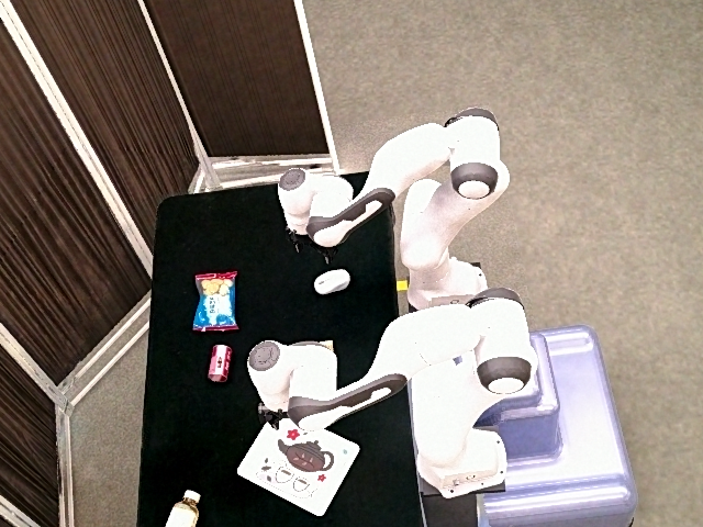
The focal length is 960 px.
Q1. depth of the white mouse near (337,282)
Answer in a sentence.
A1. From the lens, the white mouse near (337,282) is about 273 cm away.

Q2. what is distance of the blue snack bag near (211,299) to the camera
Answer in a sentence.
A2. The blue snack bag near (211,299) sits 274 cm from the camera.

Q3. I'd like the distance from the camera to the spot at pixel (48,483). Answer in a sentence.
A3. In camera coordinates, the spot at pixel (48,483) has a depth of 312 cm.

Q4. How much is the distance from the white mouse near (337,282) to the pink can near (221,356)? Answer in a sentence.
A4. The straight-line distance between the white mouse near (337,282) and the pink can near (221,356) is 39 cm.

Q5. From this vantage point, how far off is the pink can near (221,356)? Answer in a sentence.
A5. The distance between the lens and the pink can near (221,356) is 263 cm.

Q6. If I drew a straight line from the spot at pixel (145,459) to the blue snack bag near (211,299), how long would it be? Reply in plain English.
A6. Straight-line distance, the spot at pixel (145,459) to the blue snack bag near (211,299): 49 cm.

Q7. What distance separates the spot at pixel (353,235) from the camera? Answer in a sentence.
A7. The spot at pixel (353,235) has a depth from the camera of 285 cm.

